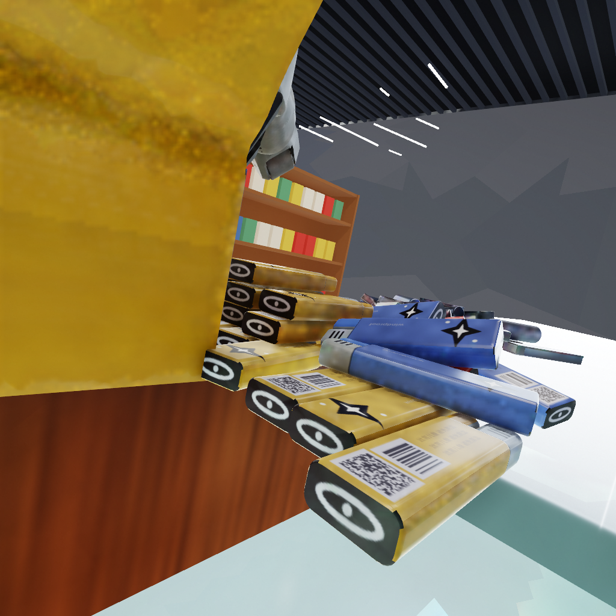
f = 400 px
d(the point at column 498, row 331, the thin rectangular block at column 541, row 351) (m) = 0.336
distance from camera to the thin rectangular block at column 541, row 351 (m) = 0.446
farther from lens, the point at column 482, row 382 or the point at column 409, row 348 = point at column 409, row 348
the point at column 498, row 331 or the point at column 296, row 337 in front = point at column 498, row 331
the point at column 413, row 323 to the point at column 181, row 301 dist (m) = 0.107
